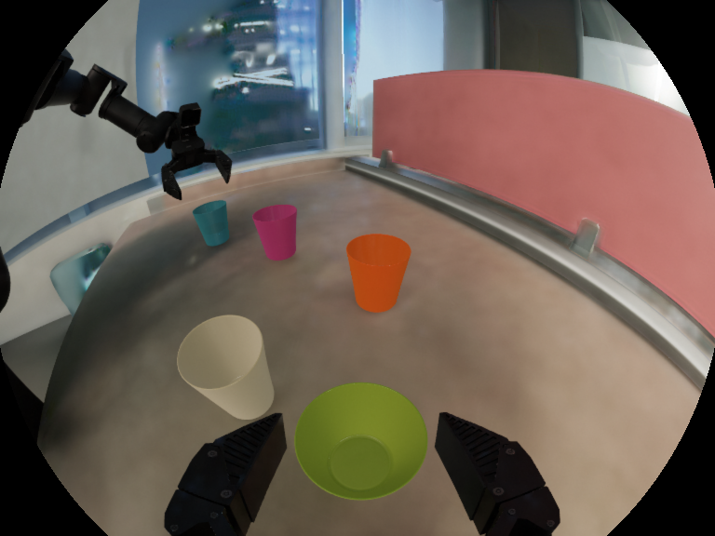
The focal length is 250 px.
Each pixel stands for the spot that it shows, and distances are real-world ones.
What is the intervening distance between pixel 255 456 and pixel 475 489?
0.096 metres

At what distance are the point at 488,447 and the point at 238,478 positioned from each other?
11.1cm

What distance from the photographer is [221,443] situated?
0.290 feet

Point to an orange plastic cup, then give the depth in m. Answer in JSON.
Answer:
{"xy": [370, 274], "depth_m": 0.286}

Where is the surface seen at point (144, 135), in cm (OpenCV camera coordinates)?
(-53.1, -33.1, 40.8)

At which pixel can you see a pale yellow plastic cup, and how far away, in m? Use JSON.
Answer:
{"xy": [232, 369], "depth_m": 0.233}

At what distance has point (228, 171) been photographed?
18.58 inches

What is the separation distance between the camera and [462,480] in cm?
8.0

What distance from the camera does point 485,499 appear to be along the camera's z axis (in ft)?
0.193

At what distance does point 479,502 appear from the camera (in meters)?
0.061

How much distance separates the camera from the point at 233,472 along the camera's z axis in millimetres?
72

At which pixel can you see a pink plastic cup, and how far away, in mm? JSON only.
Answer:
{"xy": [280, 247], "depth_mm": 422}

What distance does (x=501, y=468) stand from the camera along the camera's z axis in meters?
0.070

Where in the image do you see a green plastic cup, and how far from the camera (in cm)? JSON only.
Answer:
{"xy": [380, 424], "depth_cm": 17.9}

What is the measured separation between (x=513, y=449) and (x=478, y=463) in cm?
2.1

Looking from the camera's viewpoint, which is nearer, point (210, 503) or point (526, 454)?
point (210, 503)

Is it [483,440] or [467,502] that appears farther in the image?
[483,440]

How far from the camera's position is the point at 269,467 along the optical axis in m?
0.094

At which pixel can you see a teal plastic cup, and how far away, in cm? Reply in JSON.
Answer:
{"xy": [212, 226], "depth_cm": 46.3}

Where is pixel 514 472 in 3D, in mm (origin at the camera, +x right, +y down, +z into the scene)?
(65, 84, 65)

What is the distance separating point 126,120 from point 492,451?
0.843 metres

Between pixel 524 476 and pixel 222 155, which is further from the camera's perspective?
pixel 222 155
